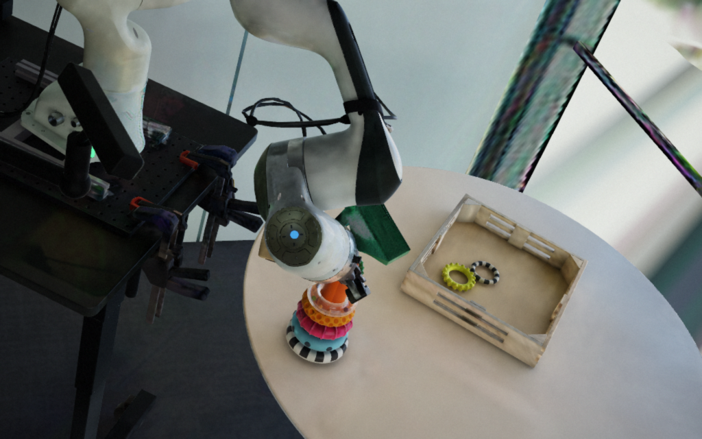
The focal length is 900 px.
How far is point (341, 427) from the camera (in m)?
1.40
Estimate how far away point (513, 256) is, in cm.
183.8
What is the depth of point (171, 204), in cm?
164.4
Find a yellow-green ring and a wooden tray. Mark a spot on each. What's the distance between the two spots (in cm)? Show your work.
Yellow-green ring: at (447, 277), depth ≈ 171.2 cm
Wooden tray: at (523, 300), depth ≈ 174.6 cm
Difference across the image ≈ 15.8 cm
Depth difference = 174.6 - 171.2 = 3.4 cm
Total distance = sqrt(difference across the image^2 + depth difference^2) = sqrt(15.8^2 + 3.4^2) = 16.2 cm
